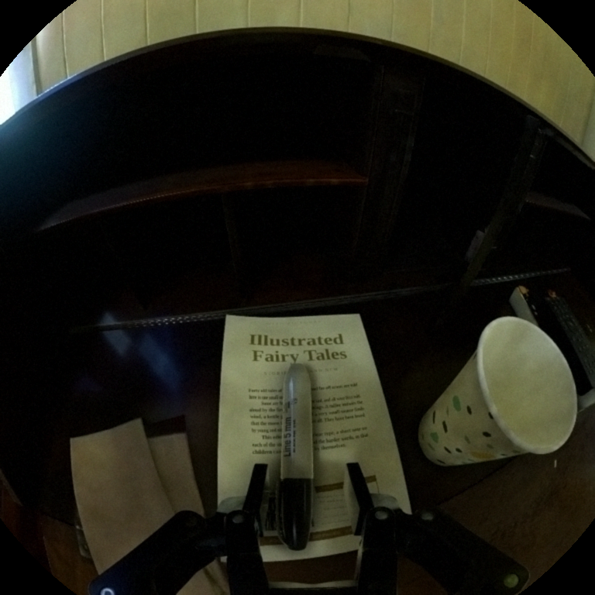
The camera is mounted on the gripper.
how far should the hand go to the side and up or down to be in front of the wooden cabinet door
5.6 inches right, 6.8 inches up
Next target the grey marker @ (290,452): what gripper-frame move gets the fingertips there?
0.4 inches left, 0.1 inches up, 0.8 inches forward
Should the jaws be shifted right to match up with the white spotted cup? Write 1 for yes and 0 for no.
1
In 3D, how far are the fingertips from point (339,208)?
9.9 inches
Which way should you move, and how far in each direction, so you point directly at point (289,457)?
0.4 inches left, 0.0 inches up
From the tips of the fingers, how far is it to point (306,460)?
0.7 inches
